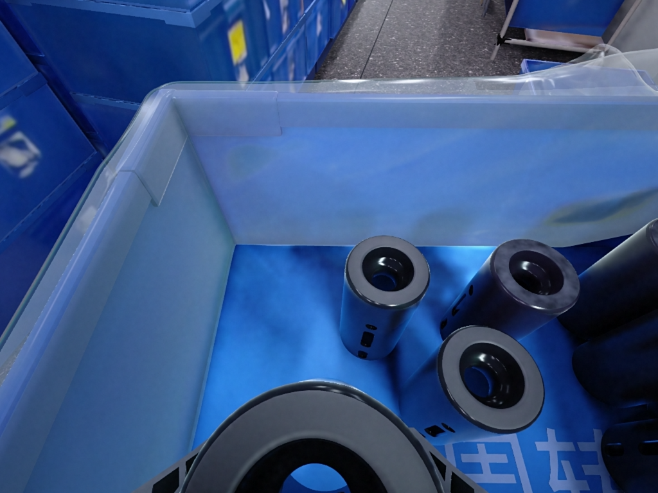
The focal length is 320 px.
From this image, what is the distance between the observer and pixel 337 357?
273 millimetres

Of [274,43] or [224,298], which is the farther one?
[274,43]

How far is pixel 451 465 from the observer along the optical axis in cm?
7.5

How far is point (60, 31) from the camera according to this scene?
0.842 m

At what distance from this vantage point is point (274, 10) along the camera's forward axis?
109.7 centimetres

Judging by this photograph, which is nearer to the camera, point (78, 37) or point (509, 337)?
point (509, 337)

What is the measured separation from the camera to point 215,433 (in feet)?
0.206

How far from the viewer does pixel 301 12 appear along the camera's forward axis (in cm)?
133.1

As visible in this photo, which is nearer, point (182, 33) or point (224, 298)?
point (224, 298)

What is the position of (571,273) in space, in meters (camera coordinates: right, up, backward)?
(0.147, -0.017, -0.192)

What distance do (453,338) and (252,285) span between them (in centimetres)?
20.2

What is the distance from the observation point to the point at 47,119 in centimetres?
92.4

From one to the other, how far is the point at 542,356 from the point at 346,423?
0.286 m

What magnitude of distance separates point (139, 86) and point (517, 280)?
1086 millimetres

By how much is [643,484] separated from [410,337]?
0.549 feet

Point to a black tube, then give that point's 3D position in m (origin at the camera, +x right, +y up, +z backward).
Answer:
(539, 285), at (0.134, -0.025, -0.203)

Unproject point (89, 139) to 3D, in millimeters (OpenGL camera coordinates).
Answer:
(-895, 400, -1188)

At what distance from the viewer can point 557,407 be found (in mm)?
252
